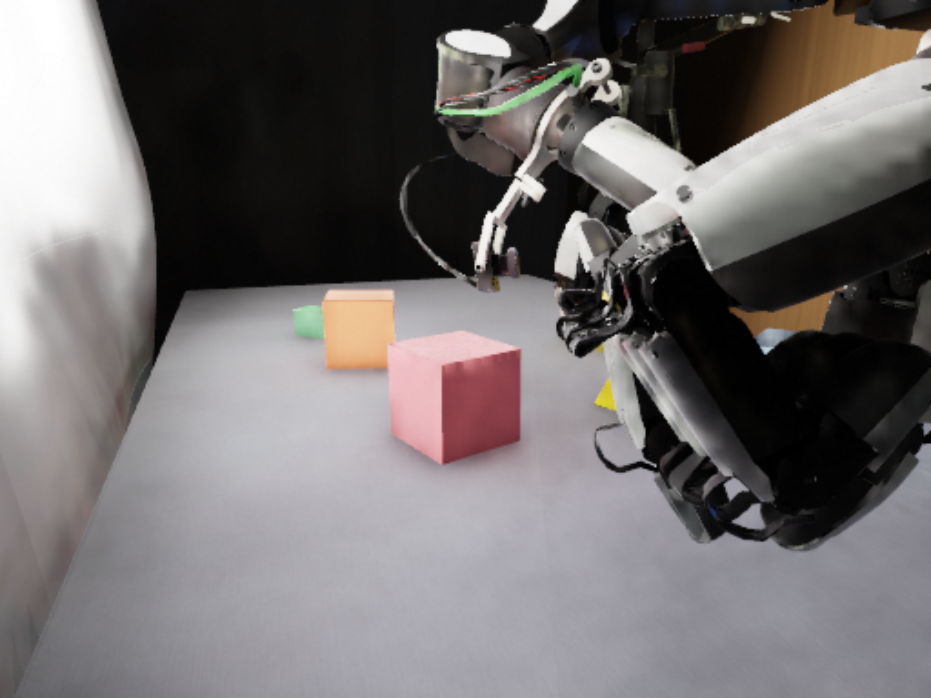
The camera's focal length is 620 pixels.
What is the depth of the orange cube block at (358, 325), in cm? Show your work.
Real size ≈ 7.0 cm
Endpoints: (358, 290), (358, 368)
Size in the image = 368 - 290 = 78 px
Depth = focal length × real size / size in the image = 620 × 7.0 / 78 = 55.6 cm
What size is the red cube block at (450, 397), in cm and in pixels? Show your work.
Real size ≈ 8.0 cm
Endpoints: (391, 401), (519, 394)
Size in the image = √((519 - 391)² + (401 - 394)²) = 128 px
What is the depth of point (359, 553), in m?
0.27
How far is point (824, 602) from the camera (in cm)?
23.6
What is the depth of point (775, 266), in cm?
14.0
